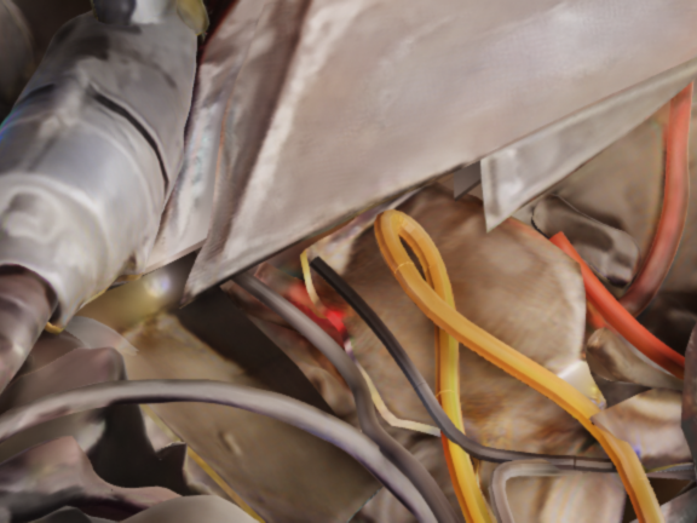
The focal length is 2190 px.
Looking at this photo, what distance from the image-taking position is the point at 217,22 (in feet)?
2.816

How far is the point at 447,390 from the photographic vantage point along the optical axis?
76.6 cm

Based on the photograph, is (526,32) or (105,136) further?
(526,32)

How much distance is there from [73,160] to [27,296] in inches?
1.97

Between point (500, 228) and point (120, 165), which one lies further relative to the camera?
point (500, 228)

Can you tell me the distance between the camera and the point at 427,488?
2.344 ft

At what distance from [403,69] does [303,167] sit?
0.054 meters

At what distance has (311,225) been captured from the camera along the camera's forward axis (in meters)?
0.802

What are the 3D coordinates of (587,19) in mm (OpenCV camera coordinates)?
(90, -91, 826)

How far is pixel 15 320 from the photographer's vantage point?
2.389 feet

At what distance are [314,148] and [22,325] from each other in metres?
0.141

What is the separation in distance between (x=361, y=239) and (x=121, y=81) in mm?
122

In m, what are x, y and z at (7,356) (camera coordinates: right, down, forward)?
(-0.112, 0.031, 0.721)

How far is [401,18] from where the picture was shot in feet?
2.715

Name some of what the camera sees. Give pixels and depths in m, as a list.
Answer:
- yellow-orange cable [634,477]: 0.725 m
- red-orange cable [628,326]: 0.819 m
- grey angular sheet [594,132]: 0.818 m
- thin dark grey cable [464,441]: 0.749 m

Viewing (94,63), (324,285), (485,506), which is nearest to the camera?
(485,506)

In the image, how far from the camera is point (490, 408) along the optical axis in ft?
2.536

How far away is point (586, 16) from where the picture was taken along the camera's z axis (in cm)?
82.7
